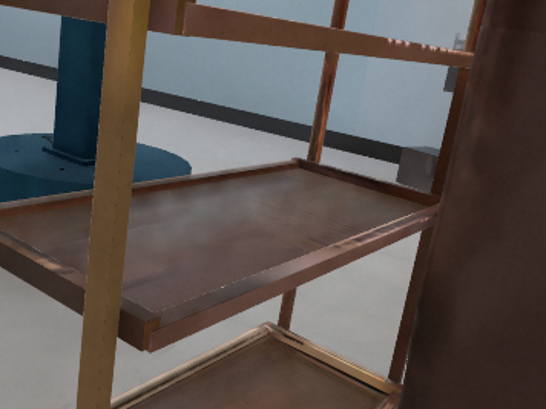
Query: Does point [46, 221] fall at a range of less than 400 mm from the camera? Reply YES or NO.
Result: NO
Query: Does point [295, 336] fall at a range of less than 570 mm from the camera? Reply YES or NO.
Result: NO
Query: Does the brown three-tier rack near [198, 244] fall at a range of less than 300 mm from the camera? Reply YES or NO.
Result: NO
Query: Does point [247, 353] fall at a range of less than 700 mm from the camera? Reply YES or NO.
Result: NO
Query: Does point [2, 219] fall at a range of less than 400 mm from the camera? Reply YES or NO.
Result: NO
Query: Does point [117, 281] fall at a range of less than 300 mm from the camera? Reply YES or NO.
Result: NO
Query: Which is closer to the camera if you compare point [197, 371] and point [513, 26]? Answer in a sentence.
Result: Point [513, 26] is closest.
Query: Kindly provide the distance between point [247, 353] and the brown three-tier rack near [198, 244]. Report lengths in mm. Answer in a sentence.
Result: It comes to 509 mm.
